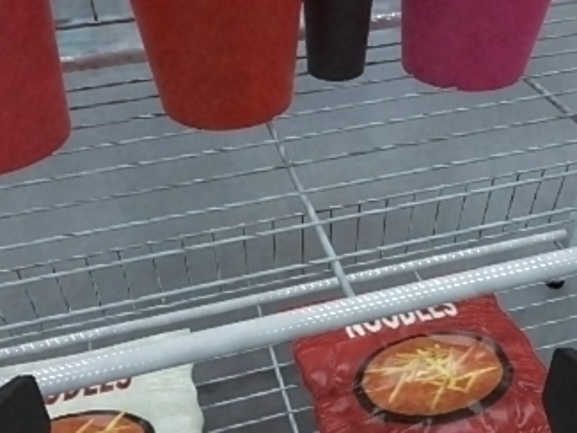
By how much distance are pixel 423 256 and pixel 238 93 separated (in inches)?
18.19

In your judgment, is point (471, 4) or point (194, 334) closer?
point (194, 334)

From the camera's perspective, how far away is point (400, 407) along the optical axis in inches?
17.08

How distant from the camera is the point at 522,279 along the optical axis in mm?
220

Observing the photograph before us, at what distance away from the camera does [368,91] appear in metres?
1.046

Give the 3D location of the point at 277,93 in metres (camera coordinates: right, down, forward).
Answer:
(-0.006, -0.066, 0.322)

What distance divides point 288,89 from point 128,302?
0.526 feet

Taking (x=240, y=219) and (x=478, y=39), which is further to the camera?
(x=240, y=219)

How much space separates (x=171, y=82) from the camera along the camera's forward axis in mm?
311

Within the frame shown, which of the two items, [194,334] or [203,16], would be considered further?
[203,16]

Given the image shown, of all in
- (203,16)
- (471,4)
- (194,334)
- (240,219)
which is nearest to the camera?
(194,334)

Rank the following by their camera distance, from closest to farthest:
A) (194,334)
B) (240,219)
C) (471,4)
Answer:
(194,334), (471,4), (240,219)

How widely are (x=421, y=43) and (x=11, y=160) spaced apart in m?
0.232

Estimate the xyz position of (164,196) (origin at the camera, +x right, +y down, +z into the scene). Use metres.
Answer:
(-0.172, -0.028, 0.819)

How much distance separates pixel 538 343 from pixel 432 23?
40.6 centimetres

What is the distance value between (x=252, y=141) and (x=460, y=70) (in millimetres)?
605

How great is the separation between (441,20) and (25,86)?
21.7 cm

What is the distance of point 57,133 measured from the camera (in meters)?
0.309

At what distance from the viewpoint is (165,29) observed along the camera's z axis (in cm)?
28.7

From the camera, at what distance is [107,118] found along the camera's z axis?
0.991 meters

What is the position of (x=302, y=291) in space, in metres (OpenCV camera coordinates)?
(0.014, 0.074, 0.570)

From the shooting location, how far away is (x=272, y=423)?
1.776 ft

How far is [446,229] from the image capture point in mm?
751
